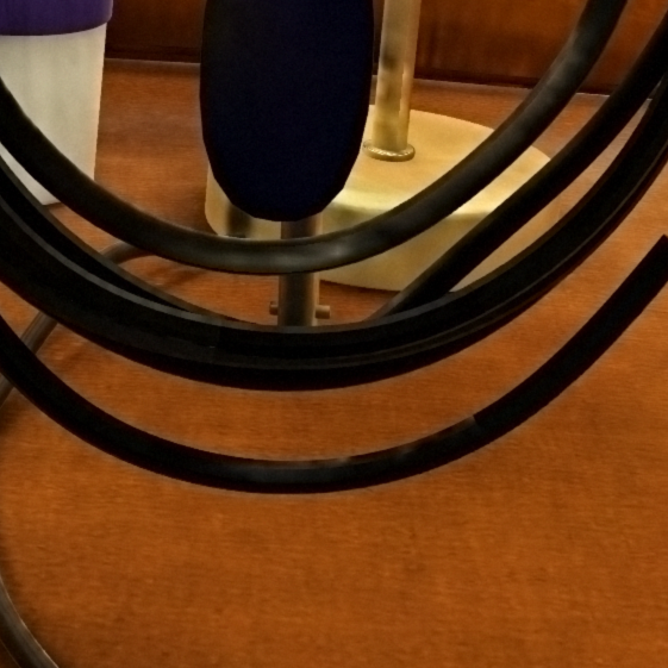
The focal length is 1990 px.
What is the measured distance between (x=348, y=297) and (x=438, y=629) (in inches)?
6.80

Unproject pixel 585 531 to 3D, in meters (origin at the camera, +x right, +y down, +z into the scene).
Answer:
(0.066, 0.052, 0.520)

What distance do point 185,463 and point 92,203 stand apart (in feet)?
0.147

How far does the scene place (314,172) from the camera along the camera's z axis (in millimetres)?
290

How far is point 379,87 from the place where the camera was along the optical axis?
0.666m

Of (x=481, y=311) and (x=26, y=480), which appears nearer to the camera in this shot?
(x=481, y=311)

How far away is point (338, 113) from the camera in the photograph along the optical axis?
0.290 metres

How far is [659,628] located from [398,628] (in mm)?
66

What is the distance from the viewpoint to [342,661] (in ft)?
1.516

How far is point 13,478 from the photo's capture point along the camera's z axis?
1.674ft

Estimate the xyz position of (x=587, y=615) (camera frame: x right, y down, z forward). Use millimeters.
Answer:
(63, 69, 489)

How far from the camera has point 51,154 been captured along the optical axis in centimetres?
30.6

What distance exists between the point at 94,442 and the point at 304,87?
69 mm

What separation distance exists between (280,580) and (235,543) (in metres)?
0.018

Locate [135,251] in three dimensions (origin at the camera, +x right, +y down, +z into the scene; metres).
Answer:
(-0.060, -0.025, 0.608)

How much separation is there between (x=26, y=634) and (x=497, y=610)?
0.119 m

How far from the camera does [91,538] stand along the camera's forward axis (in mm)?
490

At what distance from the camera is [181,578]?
0.481 metres

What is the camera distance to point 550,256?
317 millimetres
